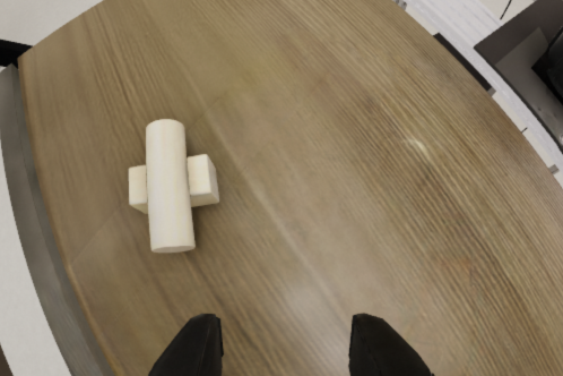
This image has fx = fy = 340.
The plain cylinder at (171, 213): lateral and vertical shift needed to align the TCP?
The move is 6.9 cm left and 2.3 cm up.
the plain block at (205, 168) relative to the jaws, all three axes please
It needs 5.1 cm left, 4.7 cm up and 11.6 cm forward.
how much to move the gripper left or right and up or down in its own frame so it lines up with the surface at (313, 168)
The sideways and vertical offset from the gripper's axis to the surface at (313, 168) is 2.7 cm right and 4.2 cm up.
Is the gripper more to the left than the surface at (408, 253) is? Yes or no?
yes
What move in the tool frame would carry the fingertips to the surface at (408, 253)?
Using the gripper's own axes, the move from the fingertips to the surface at (408, 253) is 9.5 cm right, 1.5 cm down and 10.7 cm forward.
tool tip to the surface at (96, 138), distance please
I estimate 24.2 cm.
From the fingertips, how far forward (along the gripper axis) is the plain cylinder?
Looks like 8.9 cm.
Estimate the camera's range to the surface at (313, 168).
25.6 cm or so.
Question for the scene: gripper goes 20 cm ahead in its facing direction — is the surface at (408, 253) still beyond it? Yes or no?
no
